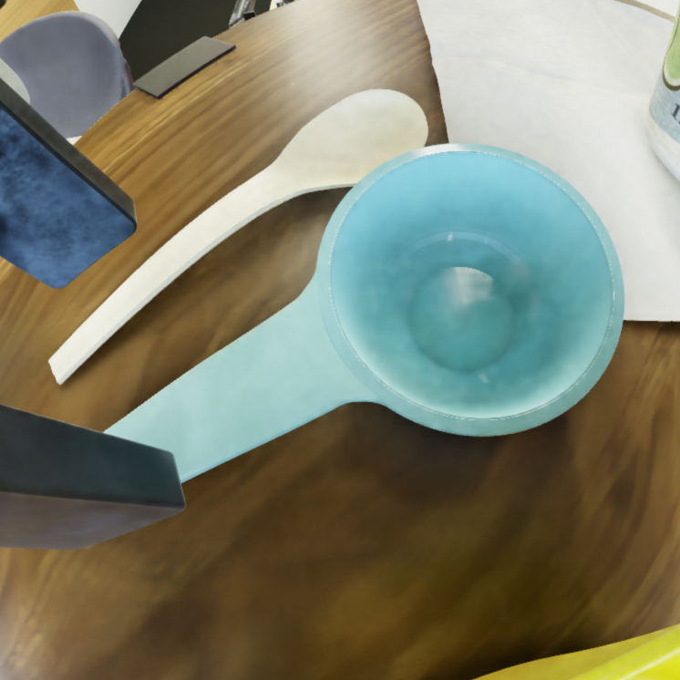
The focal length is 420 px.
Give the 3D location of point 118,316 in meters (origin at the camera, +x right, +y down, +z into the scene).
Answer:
(-0.065, -0.008, 0.111)

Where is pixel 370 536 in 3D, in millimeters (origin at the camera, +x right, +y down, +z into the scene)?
(8, 46, 92)

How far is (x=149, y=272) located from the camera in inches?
4.42

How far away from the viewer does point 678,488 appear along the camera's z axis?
87mm

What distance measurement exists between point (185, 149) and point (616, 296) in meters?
0.148

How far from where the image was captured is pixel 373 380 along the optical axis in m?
0.074

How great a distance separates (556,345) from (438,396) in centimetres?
3.1

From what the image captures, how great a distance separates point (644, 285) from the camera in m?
0.106

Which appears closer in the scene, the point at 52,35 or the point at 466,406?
the point at 466,406

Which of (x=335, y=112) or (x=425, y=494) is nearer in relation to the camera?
(x=425, y=494)

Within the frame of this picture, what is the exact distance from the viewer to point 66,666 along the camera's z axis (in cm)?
8.0

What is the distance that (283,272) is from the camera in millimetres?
118

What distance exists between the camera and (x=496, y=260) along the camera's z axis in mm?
105

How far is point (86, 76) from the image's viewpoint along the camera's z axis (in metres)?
0.990

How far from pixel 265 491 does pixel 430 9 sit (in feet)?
0.756

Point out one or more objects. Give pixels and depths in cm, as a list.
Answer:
- teal scoop [507,260]: 10.3 cm
- cream spoon [318,153]: 12.7 cm

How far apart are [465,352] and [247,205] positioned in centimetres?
7.2

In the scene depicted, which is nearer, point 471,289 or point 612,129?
point 471,289
